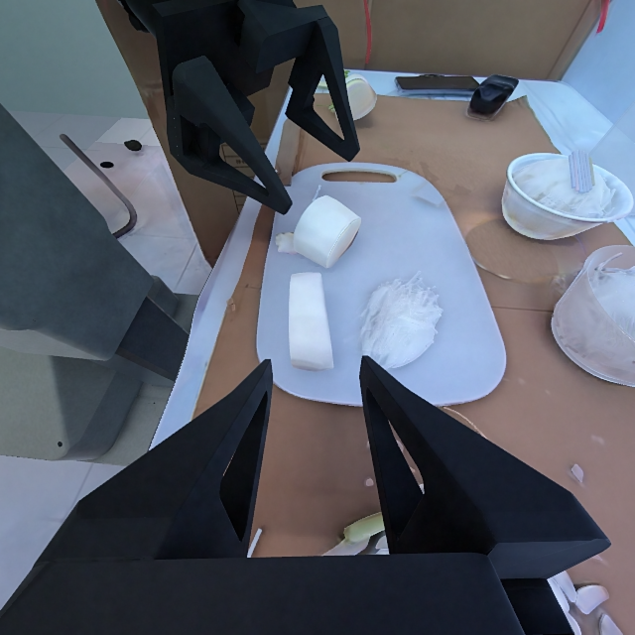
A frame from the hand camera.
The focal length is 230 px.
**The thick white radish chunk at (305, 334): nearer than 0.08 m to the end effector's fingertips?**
yes

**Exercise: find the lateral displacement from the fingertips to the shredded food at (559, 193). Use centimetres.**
24.5 cm right

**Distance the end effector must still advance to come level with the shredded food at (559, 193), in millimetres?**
174 mm

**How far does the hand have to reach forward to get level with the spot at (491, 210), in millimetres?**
228 mm

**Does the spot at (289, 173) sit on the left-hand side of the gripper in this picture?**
yes

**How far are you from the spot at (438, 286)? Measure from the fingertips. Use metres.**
0.170 m

